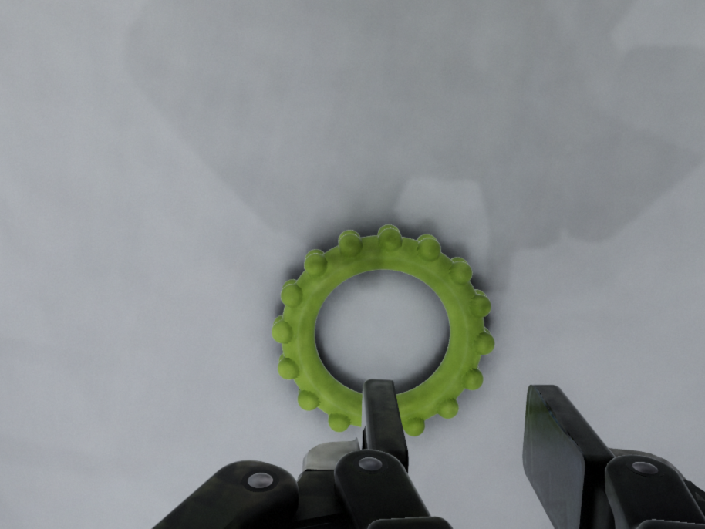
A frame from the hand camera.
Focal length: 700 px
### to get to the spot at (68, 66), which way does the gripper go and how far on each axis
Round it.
left by 0.11 m; up by 0.08 m; forward by 0.06 m

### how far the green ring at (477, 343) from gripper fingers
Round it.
0.05 m

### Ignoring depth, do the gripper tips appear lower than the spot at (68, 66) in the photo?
yes

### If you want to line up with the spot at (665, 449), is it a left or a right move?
right

